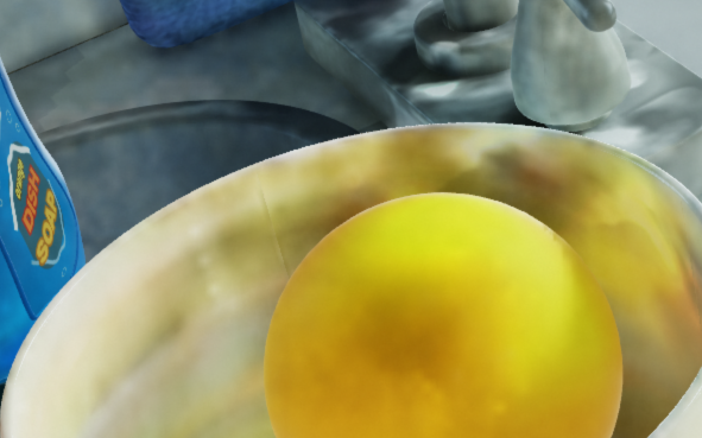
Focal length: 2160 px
**What's the distance from my viewpoint to the yellow-orange fruit at (403,399) (millimetres)?**
about 352 millimetres

**What's the distance from my viewpoint to the spot at (170,325) (millimetres)?**
about 403 millimetres

**What's the distance from my viewpoint to the spot at (403,49) (millimetres)?**
about 569 millimetres

**What's the distance from my viewpoint to the spot at (234,321) (millimetres)?**
about 412 millimetres

**What's the distance from my viewpoint to the spot at (276,316) (millimetres)?**
about 376 millimetres

